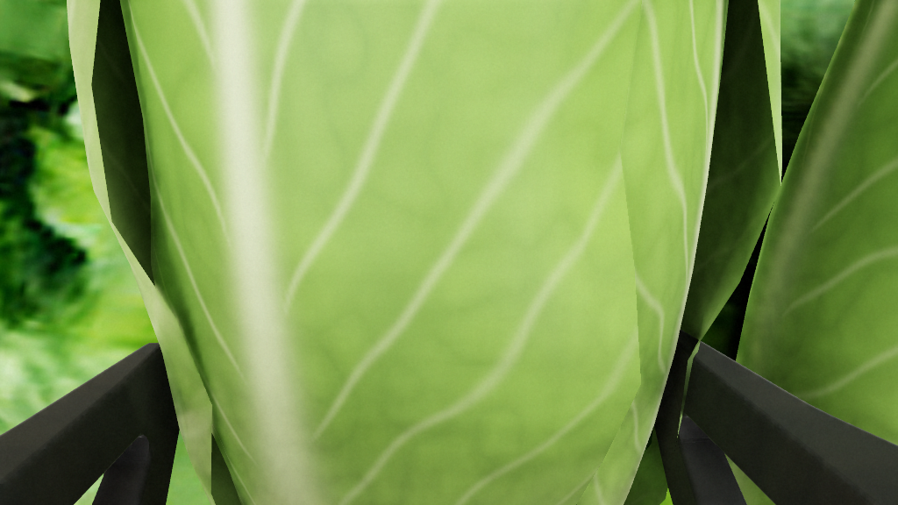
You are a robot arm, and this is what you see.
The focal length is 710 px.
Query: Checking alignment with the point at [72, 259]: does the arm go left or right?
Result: left
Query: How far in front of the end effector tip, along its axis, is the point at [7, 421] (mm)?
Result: The point at [7, 421]: 67 mm.
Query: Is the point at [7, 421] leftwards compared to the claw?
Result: Yes
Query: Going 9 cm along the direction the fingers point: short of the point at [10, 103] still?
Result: No
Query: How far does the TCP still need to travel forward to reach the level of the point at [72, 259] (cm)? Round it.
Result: Looks like 4 cm.
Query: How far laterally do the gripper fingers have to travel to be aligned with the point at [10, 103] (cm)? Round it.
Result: Something like 9 cm to the left.
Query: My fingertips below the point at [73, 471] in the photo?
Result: No.
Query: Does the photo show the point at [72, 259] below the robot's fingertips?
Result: No.
